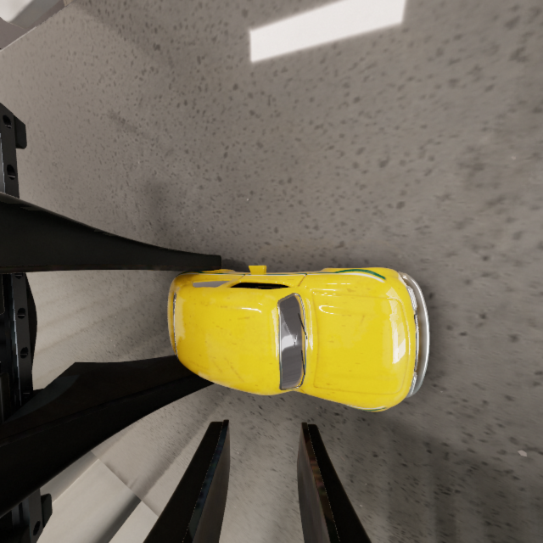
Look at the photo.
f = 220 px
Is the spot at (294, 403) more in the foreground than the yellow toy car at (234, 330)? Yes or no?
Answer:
No
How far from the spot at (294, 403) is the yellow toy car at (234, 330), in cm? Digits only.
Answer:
9
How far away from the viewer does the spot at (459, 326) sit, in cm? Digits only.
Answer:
8
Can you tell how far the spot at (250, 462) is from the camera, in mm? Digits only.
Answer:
179
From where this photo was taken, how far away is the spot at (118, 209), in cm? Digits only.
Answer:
15
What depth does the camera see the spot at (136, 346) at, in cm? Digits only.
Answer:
21
